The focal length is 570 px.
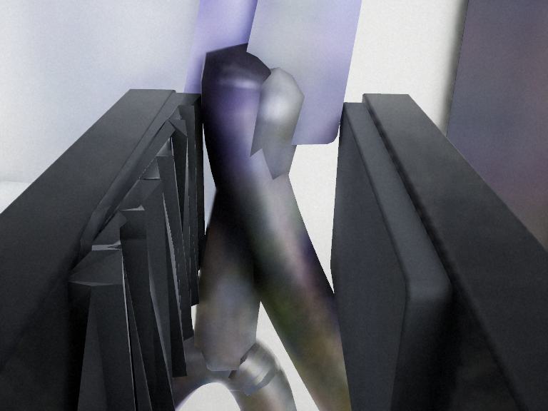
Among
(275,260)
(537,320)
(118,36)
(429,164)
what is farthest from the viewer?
(118,36)

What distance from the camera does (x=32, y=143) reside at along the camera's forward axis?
0.174m

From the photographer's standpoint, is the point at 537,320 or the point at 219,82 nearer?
the point at 537,320

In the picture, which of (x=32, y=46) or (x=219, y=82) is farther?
(x=32, y=46)

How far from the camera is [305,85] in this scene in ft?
0.245

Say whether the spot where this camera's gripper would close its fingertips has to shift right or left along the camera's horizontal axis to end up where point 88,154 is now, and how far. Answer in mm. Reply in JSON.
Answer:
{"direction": "left", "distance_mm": 17}

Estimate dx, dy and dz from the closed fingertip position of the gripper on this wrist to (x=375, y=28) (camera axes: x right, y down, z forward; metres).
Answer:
(0.030, -0.049, 0.081)

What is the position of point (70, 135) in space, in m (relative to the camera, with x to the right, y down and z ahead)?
(-0.062, -0.021, 0.173)

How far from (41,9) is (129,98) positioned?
0.355 feet

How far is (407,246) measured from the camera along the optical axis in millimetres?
43

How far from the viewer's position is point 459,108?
165 mm

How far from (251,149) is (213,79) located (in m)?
0.010

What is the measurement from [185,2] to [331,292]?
110 millimetres

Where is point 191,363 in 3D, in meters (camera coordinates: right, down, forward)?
(-0.012, 0.024, 0.085)

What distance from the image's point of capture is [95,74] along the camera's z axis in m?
0.168

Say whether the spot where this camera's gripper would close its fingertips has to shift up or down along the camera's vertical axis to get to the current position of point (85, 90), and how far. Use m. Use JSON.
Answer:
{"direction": "up", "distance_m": 0.032}

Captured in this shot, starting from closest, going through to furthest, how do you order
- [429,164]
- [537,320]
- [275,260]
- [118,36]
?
1. [537,320]
2. [429,164]
3. [275,260]
4. [118,36]

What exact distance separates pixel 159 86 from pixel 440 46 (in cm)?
8.3

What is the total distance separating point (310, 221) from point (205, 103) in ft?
0.368

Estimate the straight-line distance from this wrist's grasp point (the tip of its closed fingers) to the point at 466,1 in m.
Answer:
0.111

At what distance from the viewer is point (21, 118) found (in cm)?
17.2

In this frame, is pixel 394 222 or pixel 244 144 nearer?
pixel 394 222

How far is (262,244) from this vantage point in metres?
0.078

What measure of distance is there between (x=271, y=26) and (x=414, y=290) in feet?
0.151

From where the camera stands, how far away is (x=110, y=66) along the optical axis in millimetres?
167

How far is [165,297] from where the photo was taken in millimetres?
57

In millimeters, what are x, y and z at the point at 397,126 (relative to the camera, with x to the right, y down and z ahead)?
(14, -9, 66)
